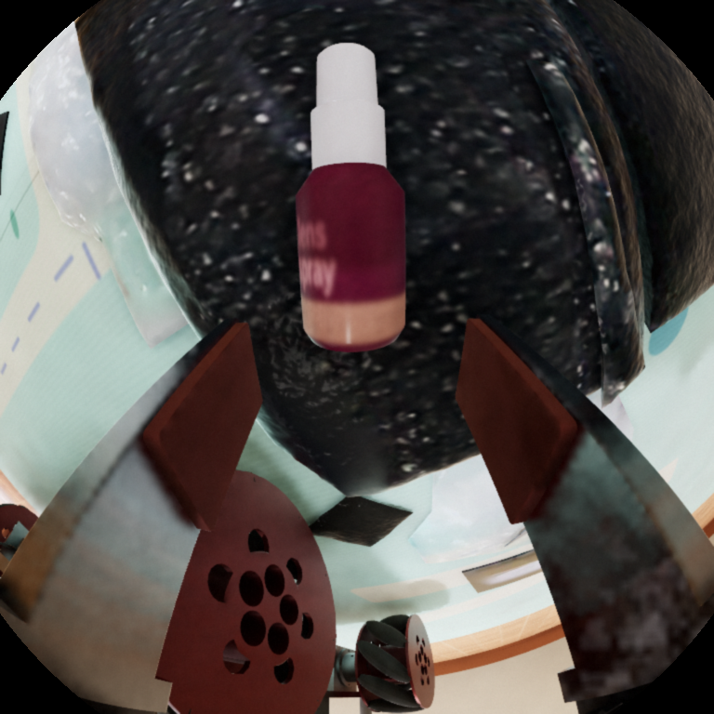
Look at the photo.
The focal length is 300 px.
> I want to know how far the flat dark pouch near [350, 522] is from the camera. Answer in cm.
That's 23.7 centimetres.
> camera to the point at [331, 216] longer than camera to the point at [419, 221]?
nope
> At what distance from the camera does the purple spray bottle near [344, 297] appear (cm)?
That's 7.3 centimetres.
> Find the depth of the point at [224, 164]. Answer in cm.
I'd estimate 8.1 centimetres.
> What's the distance to the point at [523, 145] from the camera position (cm)?
The point at [523, 145] sits about 7.7 centimetres away.
> Relative to the camera, is the point at [178, 89] farther off than the point at [275, 436]?
nope
> What's the depth to the point at [633, 205] (cm)?
About 8.6 centimetres from the camera.
